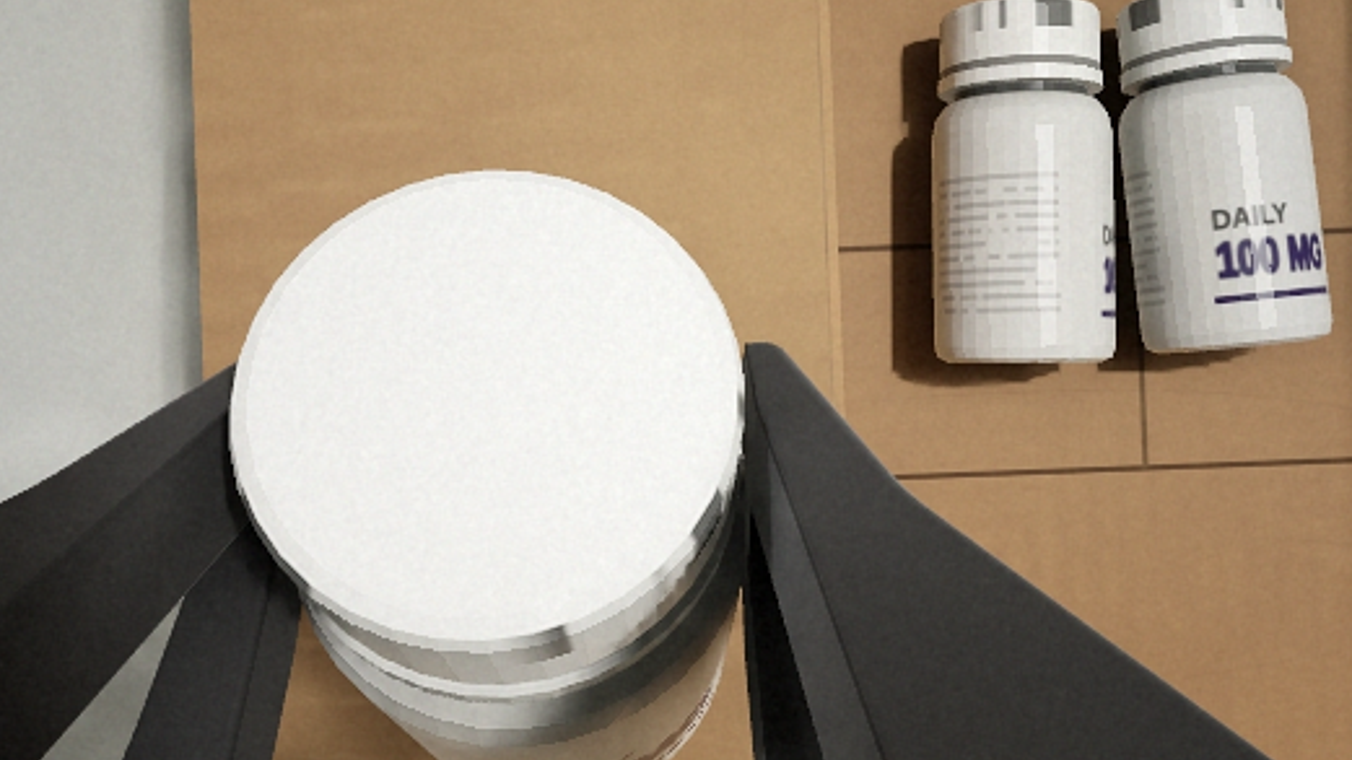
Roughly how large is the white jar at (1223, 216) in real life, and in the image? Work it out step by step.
True size ≈ 6.1 cm
Edge pixels: (1206, 62), (1239, 347)
Apparent size = √((1239 - 1206)² + (347 - 62)²) = 287 px
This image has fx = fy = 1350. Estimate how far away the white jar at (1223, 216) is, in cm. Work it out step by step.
Depth = focal length · true size / apparent size = 1350 · 6.1 / 287 = 28.7 cm
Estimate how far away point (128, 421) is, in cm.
32.5
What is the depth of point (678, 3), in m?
0.18
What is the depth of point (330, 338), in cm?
9.1
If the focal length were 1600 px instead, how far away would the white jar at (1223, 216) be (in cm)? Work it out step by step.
Depth = focal length · true size / apparent size = 1600 · 6.1 / 287 = 34.0 cm
